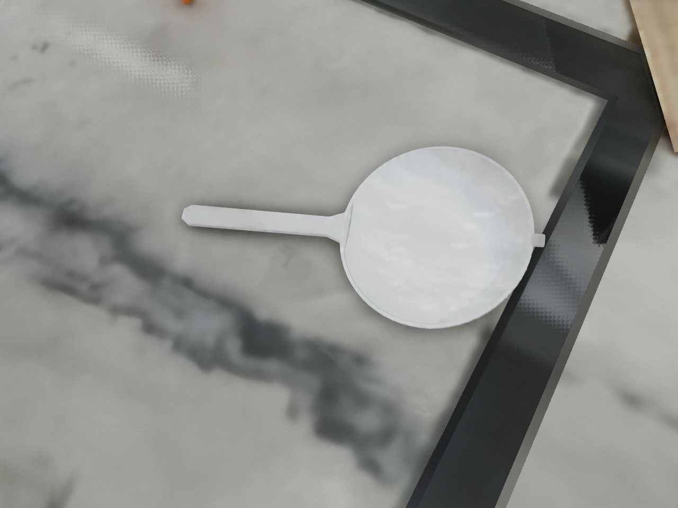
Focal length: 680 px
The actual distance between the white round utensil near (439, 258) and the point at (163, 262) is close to 18.1cm.
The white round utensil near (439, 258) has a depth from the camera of 42.9cm.
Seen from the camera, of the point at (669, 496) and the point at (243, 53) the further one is the point at (243, 53).
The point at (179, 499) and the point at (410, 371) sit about 15.6cm from each other.
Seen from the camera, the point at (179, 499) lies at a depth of 39.8cm.
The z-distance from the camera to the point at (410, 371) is 41.1cm.
